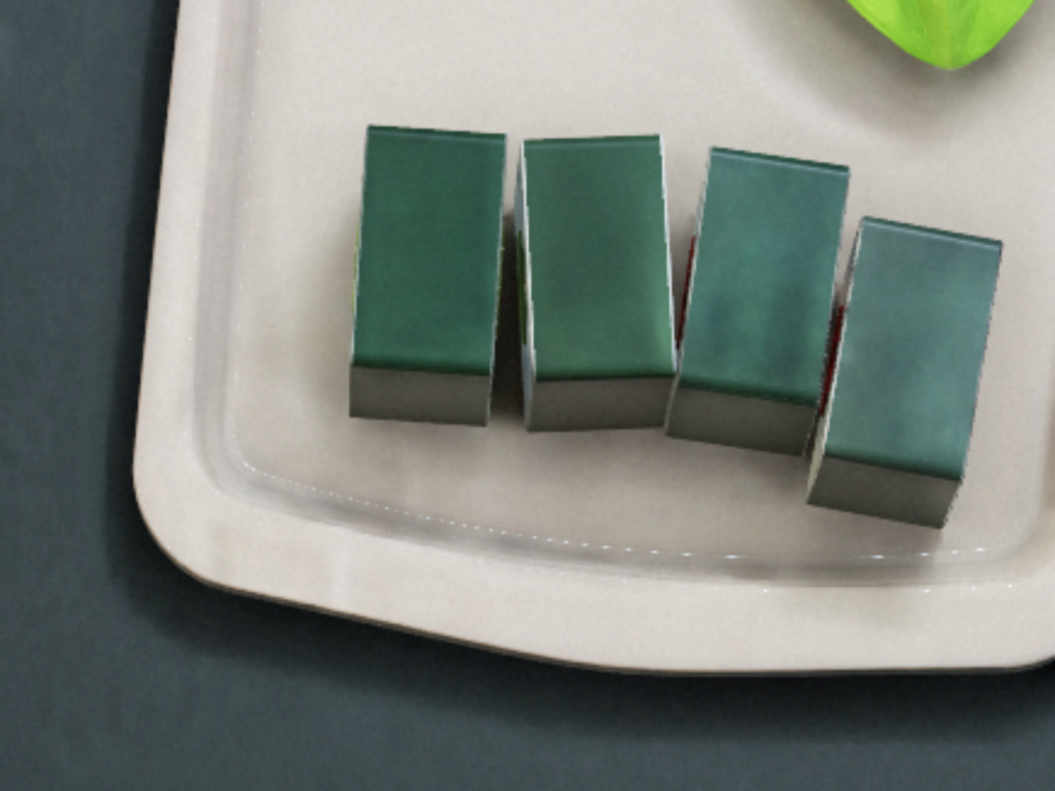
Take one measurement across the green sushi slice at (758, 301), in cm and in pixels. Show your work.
Physical size: about 2.2 cm
Edges: (684, 291), (831, 312)
Size in the image = sqrt((831 - 684)^2 + (312 - 291)^2) = 148 px
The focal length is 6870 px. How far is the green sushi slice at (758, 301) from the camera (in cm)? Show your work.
Depth = focal length * physical size / size in the image = 6870 * 2.2 / 148 = 102.1 cm
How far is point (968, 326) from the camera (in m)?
1.01
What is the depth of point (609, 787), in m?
1.03
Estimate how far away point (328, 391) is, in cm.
104.6
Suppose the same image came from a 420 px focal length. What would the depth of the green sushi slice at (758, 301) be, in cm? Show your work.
Depth = focal length * physical size / size in the image = 420 * 2.2 / 148 = 6.2 cm
